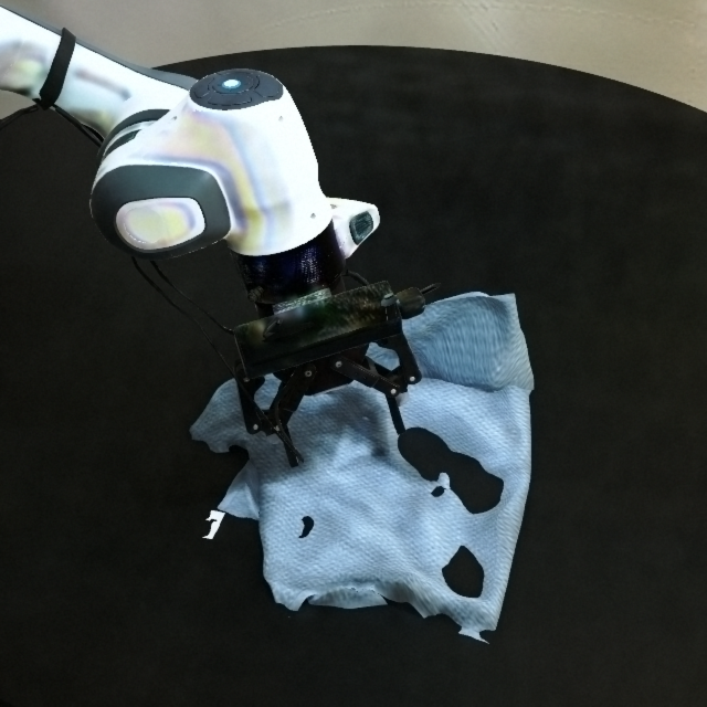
> Who's farther from the camera here, the point at (485, 368) or the point at (704, 168)? Return JSON.
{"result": "point at (704, 168)"}
> Straight-line distance, the point at (485, 368) to the point at (317, 477) in m? Return JSON.
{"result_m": 0.20}
> I need to know: is the point at (526, 207) nearer the camera than the point at (544, 464) is? Return JSON.
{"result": false}
> Judging by depth only, is the point at (112, 605) nearer to the viewer than the point at (124, 303)? Return JSON.
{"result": true}
> What's the distance to the point at (317, 477) from the camera position in m? Return JSON.
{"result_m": 2.00}
